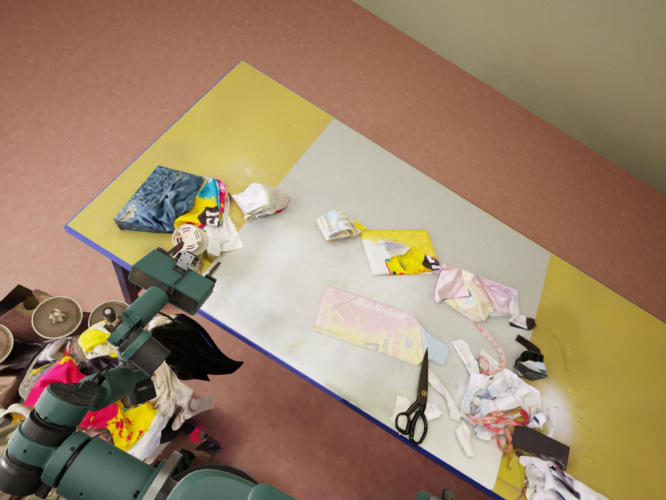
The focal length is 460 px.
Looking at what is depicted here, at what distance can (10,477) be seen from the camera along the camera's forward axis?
2.271ft

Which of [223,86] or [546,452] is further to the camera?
[223,86]

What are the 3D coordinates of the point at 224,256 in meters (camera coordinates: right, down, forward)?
(-0.327, 0.019, 1.382)

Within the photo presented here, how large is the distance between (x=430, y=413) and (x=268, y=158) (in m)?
0.968

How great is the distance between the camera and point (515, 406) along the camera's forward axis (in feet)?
4.581

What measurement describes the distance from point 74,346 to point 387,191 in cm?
108.9

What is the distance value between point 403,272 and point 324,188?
0.394 meters

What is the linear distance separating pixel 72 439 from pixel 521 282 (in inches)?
56.54

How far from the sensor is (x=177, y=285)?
0.925m

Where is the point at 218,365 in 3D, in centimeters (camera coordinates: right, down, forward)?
(-34.1, 34.5, 137.5)

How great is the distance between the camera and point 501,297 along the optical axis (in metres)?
1.576

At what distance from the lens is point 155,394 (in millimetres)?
1060

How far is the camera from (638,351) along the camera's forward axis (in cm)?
166.0

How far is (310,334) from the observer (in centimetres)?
134.8

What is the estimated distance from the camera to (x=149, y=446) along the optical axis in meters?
1.247

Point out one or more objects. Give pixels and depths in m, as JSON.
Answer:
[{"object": "flat yellow printed rectangle", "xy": [386, 251], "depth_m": 1.536}]

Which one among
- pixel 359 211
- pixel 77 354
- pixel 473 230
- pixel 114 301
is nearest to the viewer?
pixel 77 354

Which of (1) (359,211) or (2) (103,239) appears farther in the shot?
(1) (359,211)
